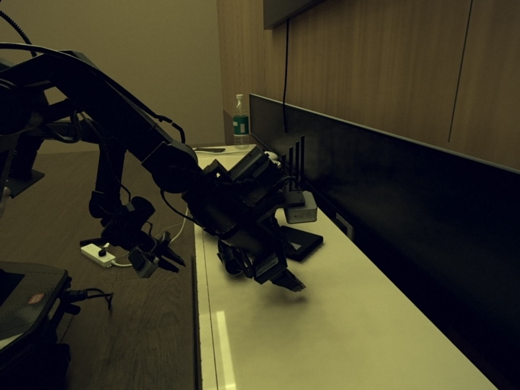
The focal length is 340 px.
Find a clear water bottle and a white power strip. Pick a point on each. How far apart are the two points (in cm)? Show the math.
Clear water bottle: pixel (240, 109), depth ≈ 146.8 cm
White power strip: pixel (107, 262), depth ≈ 142.0 cm
Offset across the image ≈ 86.3 cm
Depth offset = 146.8 - 142.0 = 4.8 cm
Total distance = sqrt(offset across the image^2 + depth offset^2) = sqrt(86.3^2 + 4.8^2) = 86.4 cm
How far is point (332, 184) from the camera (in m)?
0.856
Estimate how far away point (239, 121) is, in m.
1.484
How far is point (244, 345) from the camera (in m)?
0.429
